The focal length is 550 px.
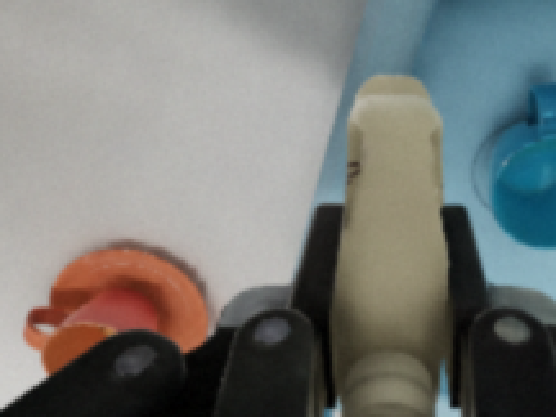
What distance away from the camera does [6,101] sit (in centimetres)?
34.2

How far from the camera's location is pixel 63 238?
1.249ft

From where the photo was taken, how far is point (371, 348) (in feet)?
0.301

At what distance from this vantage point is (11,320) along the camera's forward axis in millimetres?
418

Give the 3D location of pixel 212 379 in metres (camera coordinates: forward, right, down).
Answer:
(0.086, -0.008, 0.023)

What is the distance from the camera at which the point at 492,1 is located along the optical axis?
0.234 meters

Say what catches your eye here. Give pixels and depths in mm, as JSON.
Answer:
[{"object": "blue cup", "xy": [539, 191], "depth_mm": 272}, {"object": "cream toy soap bottle", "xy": [410, 258], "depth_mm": 93}]

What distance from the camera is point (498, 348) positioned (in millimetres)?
75

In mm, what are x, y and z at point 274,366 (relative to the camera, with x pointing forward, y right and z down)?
(78, 1, 20)

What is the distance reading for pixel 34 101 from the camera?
33.9cm

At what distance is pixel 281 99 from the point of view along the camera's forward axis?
0.313 meters
